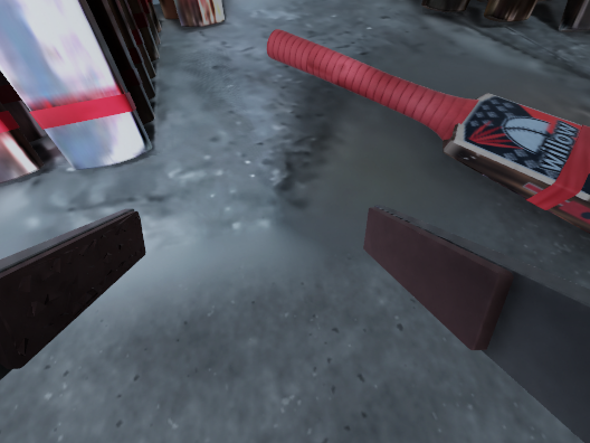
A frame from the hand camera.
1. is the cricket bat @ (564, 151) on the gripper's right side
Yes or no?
Yes
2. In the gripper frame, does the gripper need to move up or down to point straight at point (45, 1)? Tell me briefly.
Shift up.
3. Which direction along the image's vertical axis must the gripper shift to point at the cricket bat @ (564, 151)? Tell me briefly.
Move the hand up.
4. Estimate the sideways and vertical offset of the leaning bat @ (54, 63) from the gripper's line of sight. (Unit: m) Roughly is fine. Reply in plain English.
0.22 meters left and 0.12 meters up to line up with the leaning bat @ (54, 63).
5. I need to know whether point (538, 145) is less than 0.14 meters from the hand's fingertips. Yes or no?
No
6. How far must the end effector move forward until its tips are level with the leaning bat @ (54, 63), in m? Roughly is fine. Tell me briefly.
0.20 meters.
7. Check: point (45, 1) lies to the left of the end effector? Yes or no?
Yes
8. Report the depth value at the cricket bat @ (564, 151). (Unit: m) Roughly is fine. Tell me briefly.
That's 0.23 meters.
